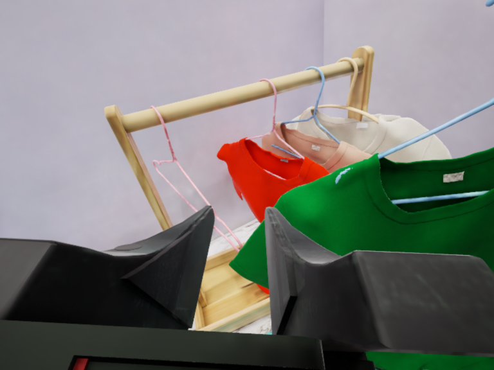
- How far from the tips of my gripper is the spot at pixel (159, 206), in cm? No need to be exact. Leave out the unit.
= 37
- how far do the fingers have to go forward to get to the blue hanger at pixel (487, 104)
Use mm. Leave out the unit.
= 114
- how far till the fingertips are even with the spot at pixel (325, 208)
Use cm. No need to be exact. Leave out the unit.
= 6
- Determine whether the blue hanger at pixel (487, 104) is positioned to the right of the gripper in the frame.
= Yes
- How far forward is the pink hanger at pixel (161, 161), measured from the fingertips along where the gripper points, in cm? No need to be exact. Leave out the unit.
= 29
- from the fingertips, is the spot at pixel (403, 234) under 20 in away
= Yes
